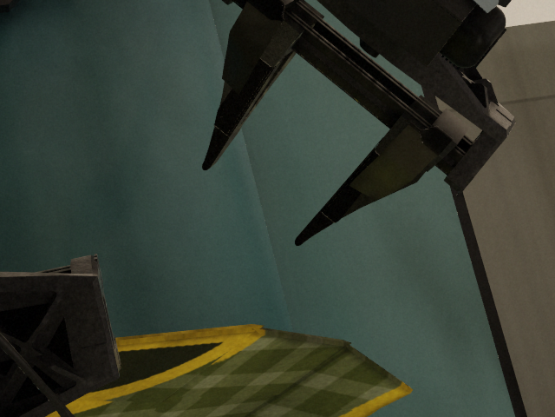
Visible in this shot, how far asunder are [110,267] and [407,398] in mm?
206

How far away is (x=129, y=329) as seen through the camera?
1.490m

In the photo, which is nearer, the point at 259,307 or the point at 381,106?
the point at 381,106

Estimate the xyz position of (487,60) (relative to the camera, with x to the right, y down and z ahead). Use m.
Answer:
(0.221, -0.155, 2.497)

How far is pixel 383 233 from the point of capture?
1.537m

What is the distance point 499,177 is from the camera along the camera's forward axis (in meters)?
2.425

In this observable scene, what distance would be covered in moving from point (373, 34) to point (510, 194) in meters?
1.343

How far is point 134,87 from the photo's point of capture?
157.9cm

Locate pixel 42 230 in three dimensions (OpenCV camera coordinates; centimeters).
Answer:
(-15.0, 1.4, 152.1)

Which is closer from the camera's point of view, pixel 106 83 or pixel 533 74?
pixel 106 83

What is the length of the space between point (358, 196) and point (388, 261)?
41.2cm

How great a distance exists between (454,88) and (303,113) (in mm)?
489

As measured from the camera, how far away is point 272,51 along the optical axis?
110.1 cm

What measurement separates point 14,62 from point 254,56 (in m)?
0.508

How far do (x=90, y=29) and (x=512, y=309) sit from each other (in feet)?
2.816

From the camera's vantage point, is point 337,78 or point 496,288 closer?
point 337,78

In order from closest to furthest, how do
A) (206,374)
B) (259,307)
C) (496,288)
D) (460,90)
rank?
(460,90) → (206,374) → (259,307) → (496,288)

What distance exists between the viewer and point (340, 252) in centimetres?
152.7

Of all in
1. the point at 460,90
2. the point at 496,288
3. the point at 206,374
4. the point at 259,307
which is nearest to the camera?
the point at 460,90

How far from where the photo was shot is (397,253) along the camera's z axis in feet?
5.019

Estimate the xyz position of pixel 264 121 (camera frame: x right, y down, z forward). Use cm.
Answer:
(-0.9, -5.8, 157.4)

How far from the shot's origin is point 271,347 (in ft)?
3.852

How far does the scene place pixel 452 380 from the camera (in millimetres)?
1487
